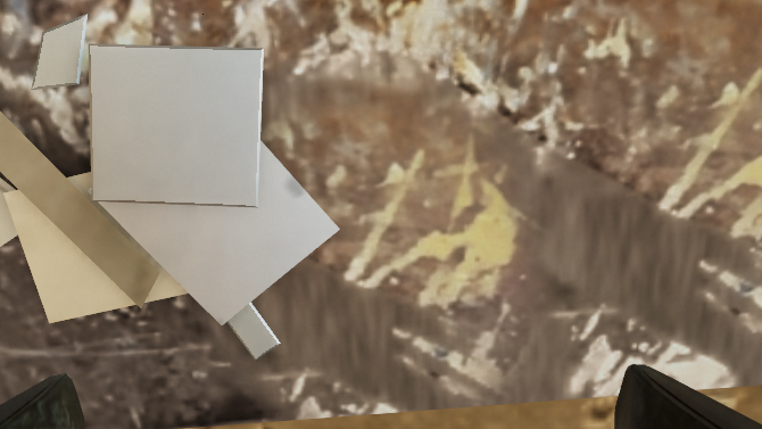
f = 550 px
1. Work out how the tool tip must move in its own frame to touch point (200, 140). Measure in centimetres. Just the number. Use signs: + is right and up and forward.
-6.3, -1.1, 17.4
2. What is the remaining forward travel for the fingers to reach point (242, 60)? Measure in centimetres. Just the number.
18.3
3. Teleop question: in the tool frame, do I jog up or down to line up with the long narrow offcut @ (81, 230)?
down
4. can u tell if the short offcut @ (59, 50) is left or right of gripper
left
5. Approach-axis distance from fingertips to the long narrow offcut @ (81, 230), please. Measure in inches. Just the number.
6.6
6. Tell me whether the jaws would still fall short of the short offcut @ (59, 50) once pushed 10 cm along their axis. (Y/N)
Y
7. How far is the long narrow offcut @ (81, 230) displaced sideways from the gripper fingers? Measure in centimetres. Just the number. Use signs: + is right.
-12.5
